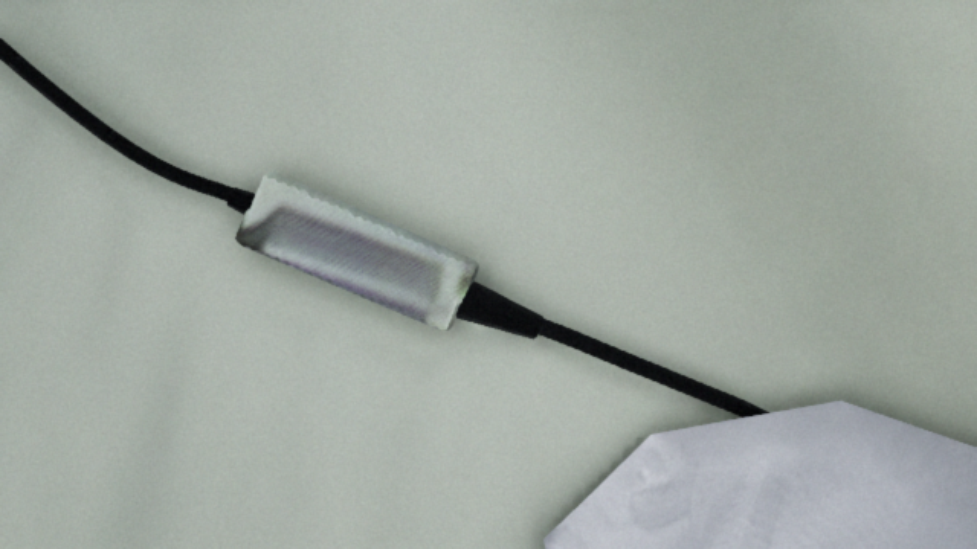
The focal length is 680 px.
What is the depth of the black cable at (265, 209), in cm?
22.3
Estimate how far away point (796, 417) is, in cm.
24.8
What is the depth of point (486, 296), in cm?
23.9
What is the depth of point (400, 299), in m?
0.233
